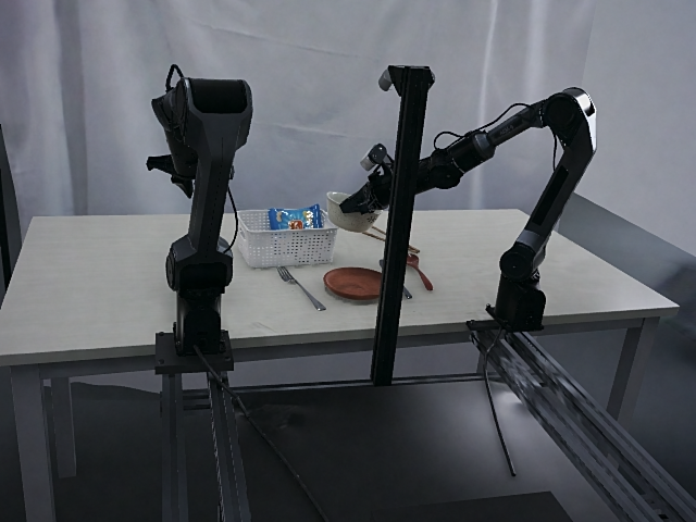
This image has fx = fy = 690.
Query: Estimate depth: the brown wooden plate at x=369, y=288. (Unit: cm) No need to be exact. Digits only.
Result: 146
Query: Which sits in front relative to the camera, the white basket at x=264, y=248 or the point at x=12, y=353?
Result: point at x=12, y=353
Query: What is the depth value of the point at x=139, y=253? (Unit: cm) No need to be exact. Digits only.
Result: 156
